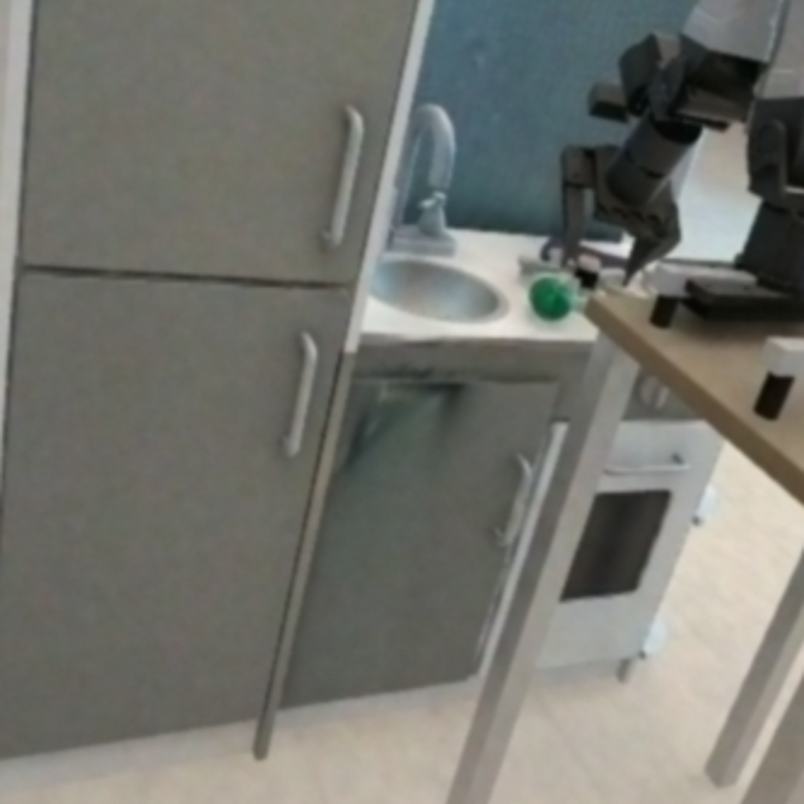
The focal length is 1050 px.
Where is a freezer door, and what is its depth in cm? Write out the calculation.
Position in the image: (232, 124)
Edge pixels: (31, 49), (398, 74)
Apparent size = sqrt((398 - 31)^2 + (74 - 49)^2) = 368 px
Actual size: about 25.9 cm
Distance = focal length * actual size / apparent size = 1050 * 25.9 / 368 = 73.9 cm
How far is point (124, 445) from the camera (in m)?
0.859
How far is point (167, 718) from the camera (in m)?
1.022
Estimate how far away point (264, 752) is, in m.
1.105
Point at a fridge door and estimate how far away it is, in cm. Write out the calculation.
Position in the image: (117, 609)
Edge pixels: (0, 511), (301, 532)
Apparent size = sqrt((301 - 0)^2 + (532 - 511)^2) = 302 px
Actual size: about 26.0 cm
Distance = focal length * actual size / apparent size = 1050 * 26.0 / 302 = 90.4 cm
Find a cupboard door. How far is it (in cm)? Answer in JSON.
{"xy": [414, 503], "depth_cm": 103.8}
